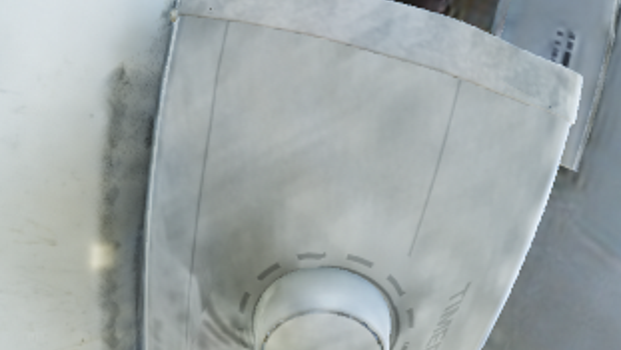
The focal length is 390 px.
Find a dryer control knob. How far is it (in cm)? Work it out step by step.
Location: (320, 317)
Edge pixels: (256, 335), (388, 335)
Size in the image = 388 - 256 = 132 px
Physical size ≈ 5.2 cm
Depth = focal length * physical size / size in the image = 390 * 5.2 / 132 = 15.4 cm
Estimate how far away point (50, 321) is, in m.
0.20
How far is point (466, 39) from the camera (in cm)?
12.9
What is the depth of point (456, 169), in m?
0.15
